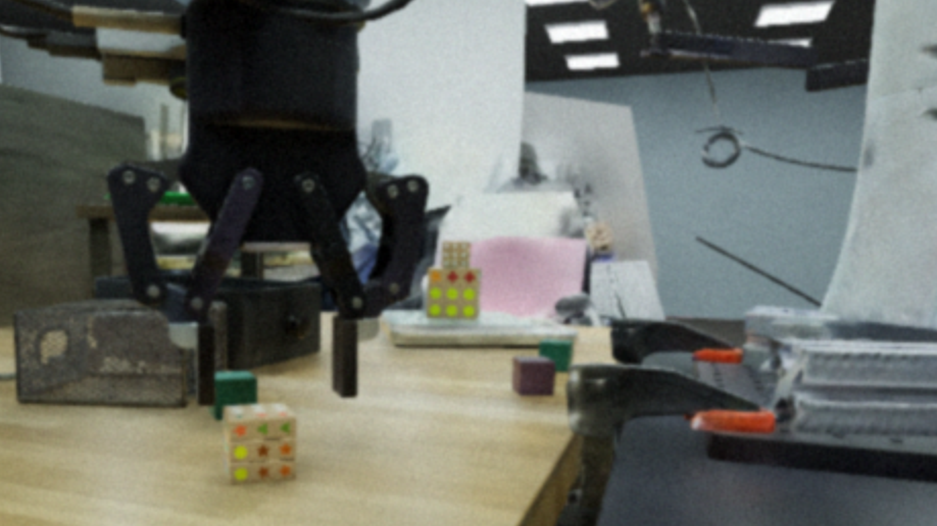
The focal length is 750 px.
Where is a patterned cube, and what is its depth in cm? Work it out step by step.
Pixel: (460, 296)
Edges: (426, 293), (479, 293)
Span in pixels = 479 - 426 = 53 px
Real span ≈ 5.7 cm
Distance from the camera = focal length · real span / span in pixels = 750 · 5.7 / 53 = 80.7 cm
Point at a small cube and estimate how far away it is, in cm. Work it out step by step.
Pixel: (256, 447)
Edges: (258, 403), (261, 482)
Span in pixels = √((261 - 258)² + (482 - 403)²) = 79 px
Real span ≈ 3.7 cm
Distance from the camera = focal length · real span / span in pixels = 750 · 3.7 / 79 = 35.1 cm
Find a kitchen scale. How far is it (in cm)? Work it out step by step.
Pixel: (419, 327)
Edges: (381, 329), (573, 329)
Span in pixels = 573 - 381 = 192 px
Real span ≈ 20.8 cm
Distance from the camera = focal length · real span / span in pixels = 750 · 20.8 / 192 = 81.2 cm
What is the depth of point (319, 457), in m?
0.380
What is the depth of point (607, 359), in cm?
72.5
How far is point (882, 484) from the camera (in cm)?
35.1
